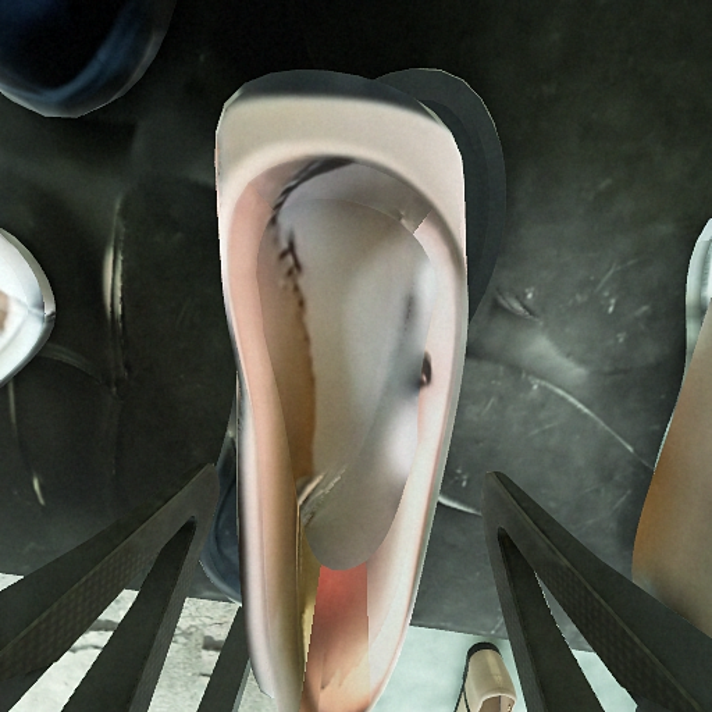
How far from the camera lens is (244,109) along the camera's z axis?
0.08m

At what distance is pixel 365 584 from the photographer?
12.3 cm

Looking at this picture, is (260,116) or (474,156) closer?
(260,116)

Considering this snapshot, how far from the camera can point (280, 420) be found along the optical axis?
11.7cm

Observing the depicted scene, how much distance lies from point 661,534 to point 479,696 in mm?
347

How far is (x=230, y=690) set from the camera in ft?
1.26

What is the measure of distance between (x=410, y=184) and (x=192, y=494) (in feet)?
0.34

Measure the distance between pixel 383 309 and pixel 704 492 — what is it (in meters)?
0.15

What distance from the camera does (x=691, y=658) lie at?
43 millimetres

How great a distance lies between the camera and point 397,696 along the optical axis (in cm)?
37.8

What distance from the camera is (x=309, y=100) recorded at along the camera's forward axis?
79 mm

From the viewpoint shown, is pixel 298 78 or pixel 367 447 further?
pixel 367 447

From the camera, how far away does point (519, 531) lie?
7.5 centimetres

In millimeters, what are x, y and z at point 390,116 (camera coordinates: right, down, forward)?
(9, -64, 79)

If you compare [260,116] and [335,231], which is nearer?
[260,116]

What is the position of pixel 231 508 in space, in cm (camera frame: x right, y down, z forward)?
(-6.0, 7.3, 14.2)

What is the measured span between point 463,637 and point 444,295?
452mm
